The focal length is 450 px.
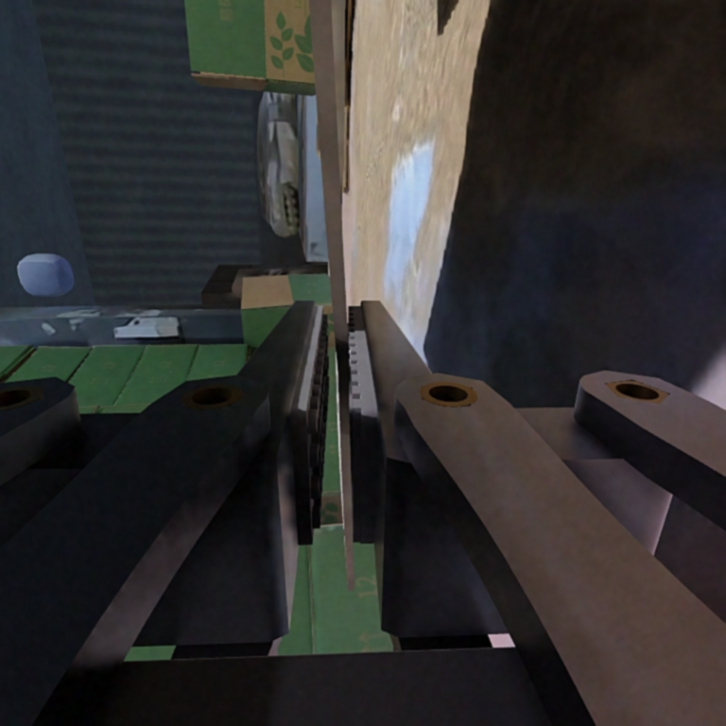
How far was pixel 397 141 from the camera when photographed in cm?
39.1

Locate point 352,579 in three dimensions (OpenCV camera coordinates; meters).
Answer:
(-0.004, 0.081, 0.165)

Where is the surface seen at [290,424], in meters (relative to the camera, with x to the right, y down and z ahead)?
(-0.009, 0.008, 0.055)

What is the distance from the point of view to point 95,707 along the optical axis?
22 mm

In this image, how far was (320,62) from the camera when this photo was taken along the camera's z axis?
56 millimetres

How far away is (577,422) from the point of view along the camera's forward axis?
0.160 feet

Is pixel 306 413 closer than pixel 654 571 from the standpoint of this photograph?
No

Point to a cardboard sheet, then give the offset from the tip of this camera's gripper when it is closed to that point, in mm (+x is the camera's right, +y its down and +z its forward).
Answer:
(329, 84), offset (2, -33, -49)

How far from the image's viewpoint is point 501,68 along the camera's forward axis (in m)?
0.20

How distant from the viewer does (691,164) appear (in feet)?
0.37

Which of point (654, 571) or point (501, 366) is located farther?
point (501, 366)

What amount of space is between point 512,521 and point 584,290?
0.15 m

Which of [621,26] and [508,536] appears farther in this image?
[621,26]

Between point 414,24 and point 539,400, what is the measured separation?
30.7 cm

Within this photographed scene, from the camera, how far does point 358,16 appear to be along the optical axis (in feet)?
1.81

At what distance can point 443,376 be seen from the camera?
0.166ft

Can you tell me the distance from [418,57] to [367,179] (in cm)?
21.6
